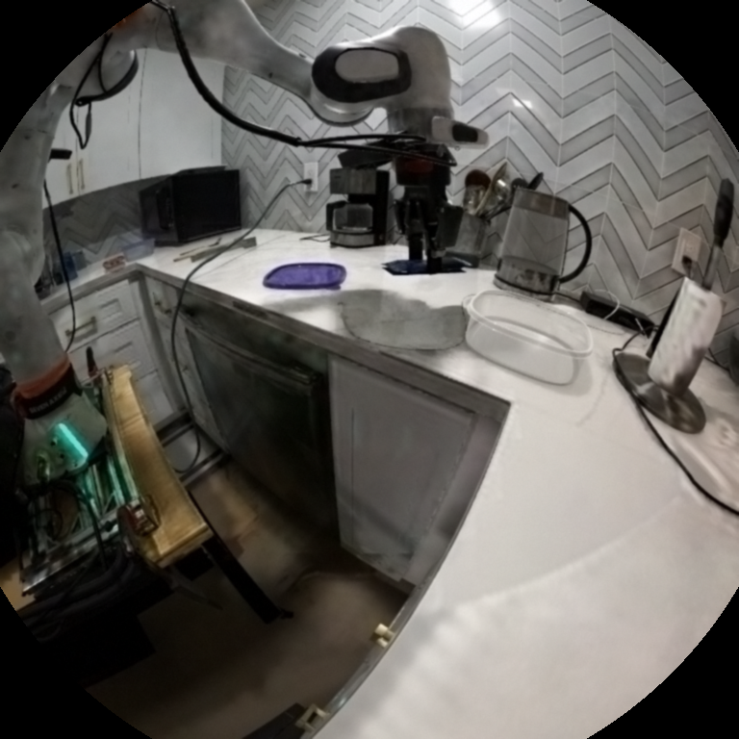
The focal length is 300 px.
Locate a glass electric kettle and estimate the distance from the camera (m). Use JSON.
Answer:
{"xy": [537, 267], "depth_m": 0.523}

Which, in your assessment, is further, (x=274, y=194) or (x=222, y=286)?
(x=274, y=194)

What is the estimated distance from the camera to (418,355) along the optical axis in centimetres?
35.0

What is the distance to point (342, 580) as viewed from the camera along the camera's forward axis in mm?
850

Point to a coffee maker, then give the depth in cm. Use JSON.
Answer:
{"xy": [358, 186], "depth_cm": 73.1}

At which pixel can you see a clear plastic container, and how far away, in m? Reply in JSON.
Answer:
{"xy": [507, 344], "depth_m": 0.318}

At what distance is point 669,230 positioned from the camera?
0.422 metres

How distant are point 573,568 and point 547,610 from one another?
39 millimetres

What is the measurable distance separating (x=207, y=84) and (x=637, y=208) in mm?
1966

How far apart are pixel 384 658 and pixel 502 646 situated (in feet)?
0.221

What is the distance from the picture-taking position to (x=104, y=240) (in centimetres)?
107.1

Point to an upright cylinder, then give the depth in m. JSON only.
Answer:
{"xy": [695, 328], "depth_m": 0.217}

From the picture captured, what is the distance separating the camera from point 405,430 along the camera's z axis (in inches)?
16.36

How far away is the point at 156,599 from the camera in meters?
0.564

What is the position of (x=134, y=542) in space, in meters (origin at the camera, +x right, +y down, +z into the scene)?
(-0.277, 0.204, 0.227)

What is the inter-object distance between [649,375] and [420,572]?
2.365 feet

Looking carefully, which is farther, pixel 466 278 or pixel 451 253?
pixel 451 253

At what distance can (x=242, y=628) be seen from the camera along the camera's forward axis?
648 mm

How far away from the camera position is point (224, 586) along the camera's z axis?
0.767 meters

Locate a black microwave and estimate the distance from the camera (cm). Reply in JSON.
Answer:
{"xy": [216, 200], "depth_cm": 109.6}

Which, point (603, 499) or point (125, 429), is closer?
point (603, 499)

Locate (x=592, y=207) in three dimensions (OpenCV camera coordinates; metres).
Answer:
(0.590, -0.429, 0.541)
